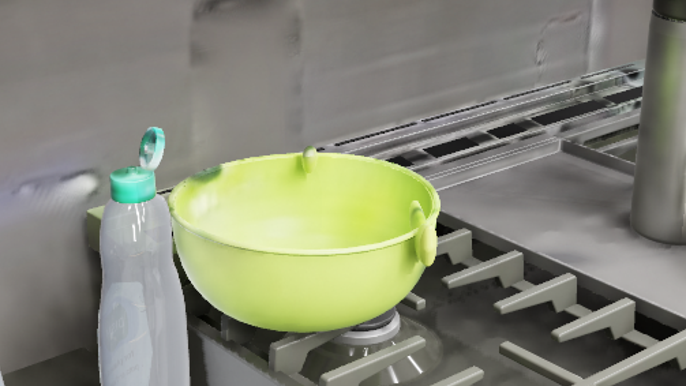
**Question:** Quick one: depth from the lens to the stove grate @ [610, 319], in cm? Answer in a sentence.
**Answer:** The camera's distance to the stove grate @ [610, 319] comes out to 91.6 centimetres.

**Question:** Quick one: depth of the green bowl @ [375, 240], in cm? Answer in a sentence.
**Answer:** The camera's distance to the green bowl @ [375, 240] comes out to 98.2 centimetres.

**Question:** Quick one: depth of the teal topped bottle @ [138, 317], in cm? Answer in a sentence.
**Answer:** The camera's distance to the teal topped bottle @ [138, 317] comes out to 84.5 centimetres.

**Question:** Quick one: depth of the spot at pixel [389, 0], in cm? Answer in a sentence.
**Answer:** The camera's distance to the spot at pixel [389, 0] comes out to 120.5 centimetres.

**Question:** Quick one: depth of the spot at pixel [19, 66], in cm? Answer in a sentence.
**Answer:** The camera's distance to the spot at pixel [19, 66] comes out to 97.2 centimetres.

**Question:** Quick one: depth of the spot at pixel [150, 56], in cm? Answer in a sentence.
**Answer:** The camera's distance to the spot at pixel [150, 56] comes out to 104.7 centimetres.

